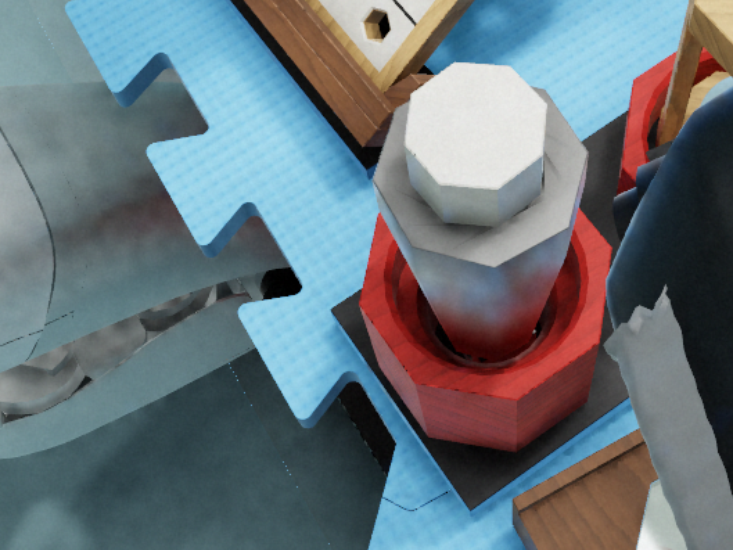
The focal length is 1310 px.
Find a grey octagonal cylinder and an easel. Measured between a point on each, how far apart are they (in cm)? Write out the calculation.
Grey octagonal cylinder: pixel (463, 119), depth ≈ 21.9 cm
Easel: pixel (348, 122), depth ≈ 34.4 cm
Gap across the image ≈ 2.3 cm
Depth gap = 34.4 − 21.9 = 12.5 cm
Distance = √(gap across the image² + depth gap²) = √(2.3² + 12.5²) = 12.7 cm
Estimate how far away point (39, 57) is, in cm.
80.7
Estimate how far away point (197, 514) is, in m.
0.69
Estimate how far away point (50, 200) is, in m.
0.45
